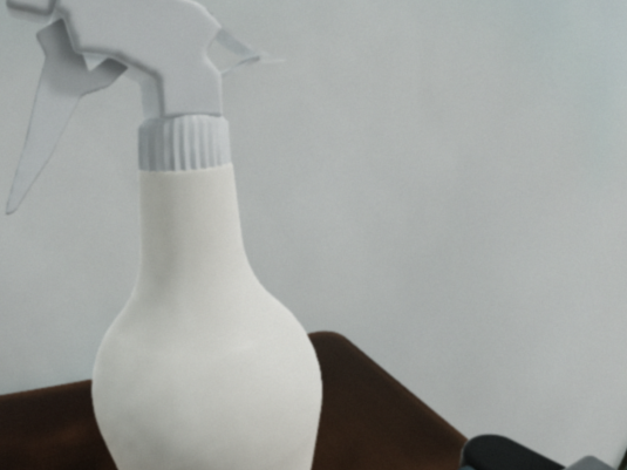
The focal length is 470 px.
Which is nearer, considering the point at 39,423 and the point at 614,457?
the point at 39,423

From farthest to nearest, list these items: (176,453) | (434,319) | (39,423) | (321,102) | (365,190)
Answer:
1. (434,319)
2. (365,190)
3. (321,102)
4. (39,423)
5. (176,453)

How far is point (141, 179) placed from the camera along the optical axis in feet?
0.45

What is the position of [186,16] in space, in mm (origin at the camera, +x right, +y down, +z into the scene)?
(-37, -65, 125)

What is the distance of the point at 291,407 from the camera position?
0.14 meters

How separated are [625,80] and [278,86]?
50.4cm

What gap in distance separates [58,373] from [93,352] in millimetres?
32

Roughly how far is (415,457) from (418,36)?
31.1cm

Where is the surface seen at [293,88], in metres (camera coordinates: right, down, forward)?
(-0.013, -0.104, 0.318)

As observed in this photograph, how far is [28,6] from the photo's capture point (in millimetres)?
101

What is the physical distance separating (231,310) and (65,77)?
87mm

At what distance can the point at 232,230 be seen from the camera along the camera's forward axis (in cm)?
14.7

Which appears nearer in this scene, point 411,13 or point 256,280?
point 256,280

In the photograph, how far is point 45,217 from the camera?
0.26m

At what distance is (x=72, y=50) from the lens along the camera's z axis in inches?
4.46

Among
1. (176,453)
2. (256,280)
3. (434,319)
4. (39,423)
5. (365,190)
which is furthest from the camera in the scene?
(434,319)

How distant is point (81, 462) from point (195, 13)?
225mm

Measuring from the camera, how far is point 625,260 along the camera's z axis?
0.62m

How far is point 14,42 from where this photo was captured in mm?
227

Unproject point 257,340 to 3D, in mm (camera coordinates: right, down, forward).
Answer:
(-18, 33, 144)

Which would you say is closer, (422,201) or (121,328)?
(121,328)

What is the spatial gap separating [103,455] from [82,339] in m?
0.10

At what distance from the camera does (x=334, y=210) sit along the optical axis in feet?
1.17
